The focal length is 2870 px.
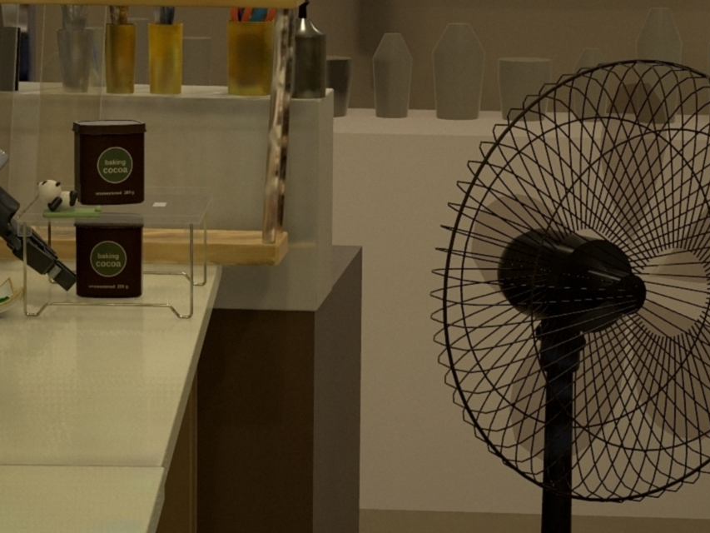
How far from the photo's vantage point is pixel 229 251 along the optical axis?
430.2 centimetres

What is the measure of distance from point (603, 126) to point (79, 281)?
2.506ft

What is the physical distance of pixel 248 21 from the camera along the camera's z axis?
455.2 cm

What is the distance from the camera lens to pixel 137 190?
13.106 feet

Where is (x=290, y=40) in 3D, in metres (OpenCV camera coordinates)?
(-0.099, -0.345, 4.379)

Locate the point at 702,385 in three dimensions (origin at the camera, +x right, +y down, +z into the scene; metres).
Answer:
(0.501, 0.171, 4.141)

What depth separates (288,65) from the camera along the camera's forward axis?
14.381ft

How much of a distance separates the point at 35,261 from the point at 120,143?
20.0 cm

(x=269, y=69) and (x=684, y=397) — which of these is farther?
(x=269, y=69)

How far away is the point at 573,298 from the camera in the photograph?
4.217m

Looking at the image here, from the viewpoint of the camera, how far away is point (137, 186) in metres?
3.994

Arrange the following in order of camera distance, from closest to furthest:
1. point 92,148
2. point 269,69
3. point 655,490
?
1. point 92,148
2. point 655,490
3. point 269,69

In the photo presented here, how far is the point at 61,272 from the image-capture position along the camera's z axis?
400.9 centimetres

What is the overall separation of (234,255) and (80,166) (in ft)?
1.323

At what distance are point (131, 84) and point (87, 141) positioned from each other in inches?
22.36

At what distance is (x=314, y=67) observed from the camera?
4464 millimetres

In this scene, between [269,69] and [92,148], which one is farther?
[269,69]
